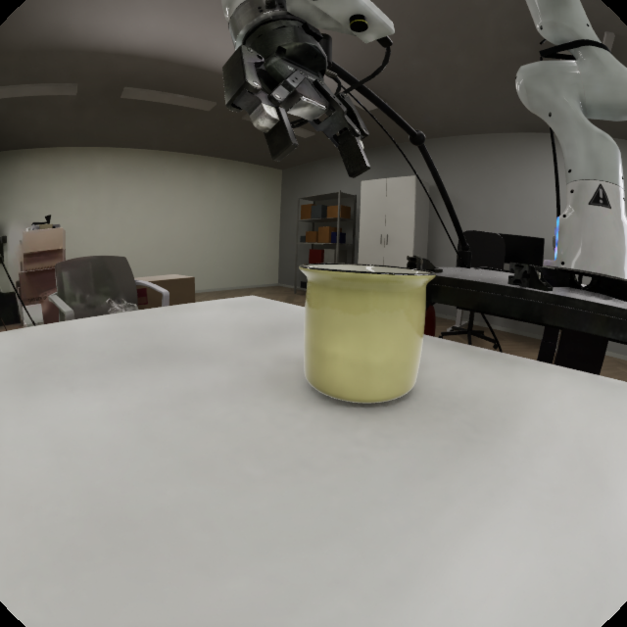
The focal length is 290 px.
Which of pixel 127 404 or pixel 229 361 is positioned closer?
pixel 127 404

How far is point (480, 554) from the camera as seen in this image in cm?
6.8

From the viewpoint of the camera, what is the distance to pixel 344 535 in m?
0.086

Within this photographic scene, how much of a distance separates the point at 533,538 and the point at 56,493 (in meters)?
0.200

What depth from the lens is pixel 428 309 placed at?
416 mm

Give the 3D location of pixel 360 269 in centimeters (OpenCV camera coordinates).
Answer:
(4.0, -3.7, 24.5)

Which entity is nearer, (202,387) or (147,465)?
(147,465)

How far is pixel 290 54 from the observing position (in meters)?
0.184

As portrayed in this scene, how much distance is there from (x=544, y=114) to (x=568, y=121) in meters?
0.059

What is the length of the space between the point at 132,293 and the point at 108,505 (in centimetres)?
162.0

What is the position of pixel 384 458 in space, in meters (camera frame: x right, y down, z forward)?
(0.035, 0.072, 0.130)

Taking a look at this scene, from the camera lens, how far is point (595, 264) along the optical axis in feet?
0.899

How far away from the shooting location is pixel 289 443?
0.470 feet

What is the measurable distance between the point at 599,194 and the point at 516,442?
40.6 centimetres

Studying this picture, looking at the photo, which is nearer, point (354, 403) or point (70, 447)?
point (70, 447)

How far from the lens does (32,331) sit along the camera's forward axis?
0.284 meters

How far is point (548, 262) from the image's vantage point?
1.196 feet

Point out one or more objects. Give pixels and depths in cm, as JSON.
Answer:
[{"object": "yellow mug", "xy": [371, 364], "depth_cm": 17.1}]
